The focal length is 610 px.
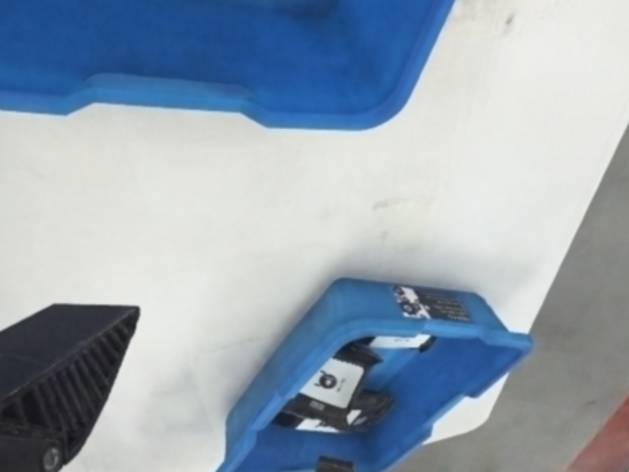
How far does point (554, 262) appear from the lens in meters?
0.649

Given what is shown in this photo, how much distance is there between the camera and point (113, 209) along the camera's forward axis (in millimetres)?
443

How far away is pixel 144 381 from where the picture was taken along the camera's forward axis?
630 millimetres

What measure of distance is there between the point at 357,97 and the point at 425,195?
20.2cm

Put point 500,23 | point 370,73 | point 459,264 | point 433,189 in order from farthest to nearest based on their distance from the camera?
point 459,264 → point 433,189 → point 500,23 → point 370,73

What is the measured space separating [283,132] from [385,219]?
0.464 feet

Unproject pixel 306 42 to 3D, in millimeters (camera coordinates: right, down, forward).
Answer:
(-4, -107, 338)

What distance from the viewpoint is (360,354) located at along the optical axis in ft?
1.993

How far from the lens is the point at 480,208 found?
1.782 ft

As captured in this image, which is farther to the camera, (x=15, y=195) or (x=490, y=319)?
(x=490, y=319)

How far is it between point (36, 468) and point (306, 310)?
472 mm

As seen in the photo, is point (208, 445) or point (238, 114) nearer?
point (238, 114)

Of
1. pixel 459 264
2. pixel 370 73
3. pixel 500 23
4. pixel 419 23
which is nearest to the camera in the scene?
pixel 419 23

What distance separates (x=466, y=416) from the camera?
0.944 metres

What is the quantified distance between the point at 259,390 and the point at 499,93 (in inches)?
15.06

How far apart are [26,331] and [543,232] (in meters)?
0.533

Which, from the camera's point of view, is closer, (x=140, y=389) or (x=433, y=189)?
(x=433, y=189)

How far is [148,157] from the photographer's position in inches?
16.29

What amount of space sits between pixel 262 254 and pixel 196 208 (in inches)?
3.20

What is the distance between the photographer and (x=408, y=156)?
46.9cm

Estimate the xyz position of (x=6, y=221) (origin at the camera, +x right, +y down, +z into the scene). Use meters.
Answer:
(-0.205, -0.010, 0.429)

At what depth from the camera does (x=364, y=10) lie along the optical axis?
1.069 feet

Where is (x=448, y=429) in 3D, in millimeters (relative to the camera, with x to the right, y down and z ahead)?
(214, 306, 970)
